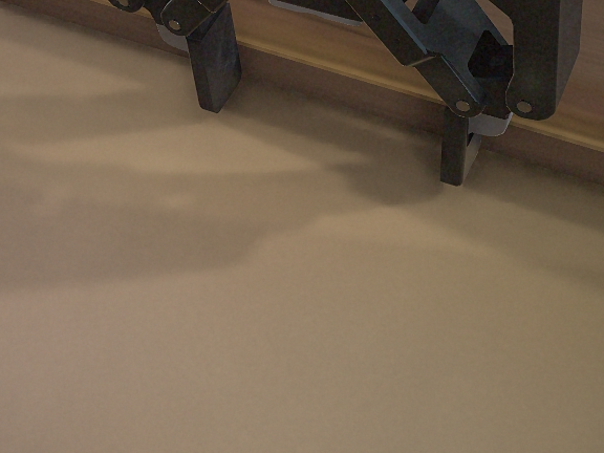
Which object, the point at (451, 100) or the point at (362, 103), has more distance to the camera? Answer: point at (362, 103)
What's the 3D distance the point at (362, 103) to the point at (451, 100) in metres? Answer: 0.063
What's the 3D distance the point at (434, 101) to the point at (214, 39) in metres? Answer: 0.079
Of the two, the point at (214, 39) and the point at (475, 115), which is closest to the camera? Answer: point at (475, 115)
Can you estimate how far the point at (208, 19) is from the point at (475, 115) in metres? Answer: 0.098
How far is the point at (434, 101) from me, looking through this camera in metres? Answer: 0.313
whether the point at (208, 19) is farther from the viewer than the point at (398, 11)
(yes/no) Answer: Yes.
